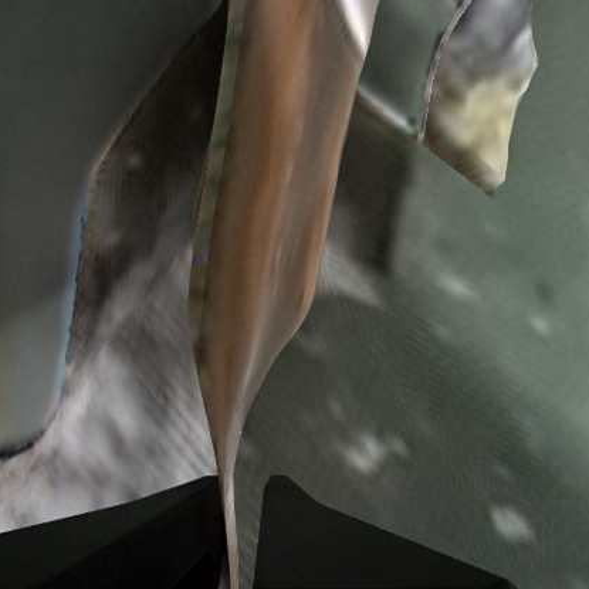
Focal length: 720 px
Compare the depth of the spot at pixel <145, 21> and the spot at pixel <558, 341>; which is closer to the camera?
the spot at pixel <145, 21>
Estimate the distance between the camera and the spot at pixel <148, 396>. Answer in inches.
7.7 inches
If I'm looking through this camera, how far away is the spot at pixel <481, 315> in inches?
8.2 inches
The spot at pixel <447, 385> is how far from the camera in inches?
8.4 inches
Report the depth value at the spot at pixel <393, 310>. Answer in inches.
8.6 inches
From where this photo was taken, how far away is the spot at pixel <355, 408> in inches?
8.2 inches
